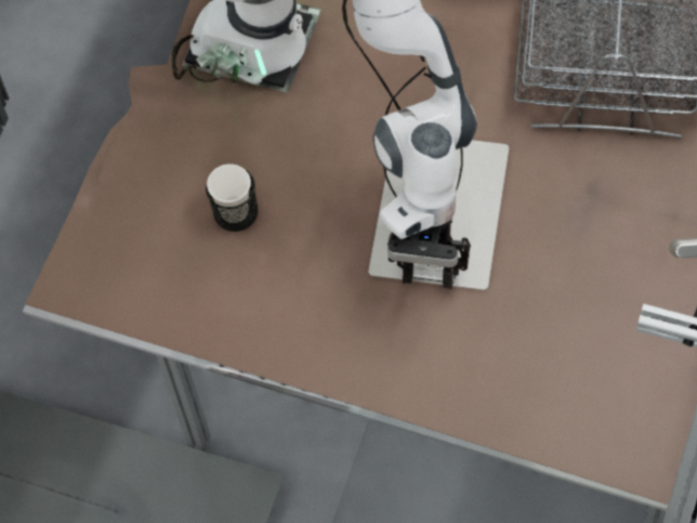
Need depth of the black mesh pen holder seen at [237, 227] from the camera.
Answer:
3.44 metres.
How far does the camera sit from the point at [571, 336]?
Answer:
3.30 metres.
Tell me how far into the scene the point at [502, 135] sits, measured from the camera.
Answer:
3.50 metres.
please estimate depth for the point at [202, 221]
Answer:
3.45 metres.
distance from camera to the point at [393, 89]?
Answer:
3.56 metres.
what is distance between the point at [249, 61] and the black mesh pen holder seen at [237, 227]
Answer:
0.34 metres.
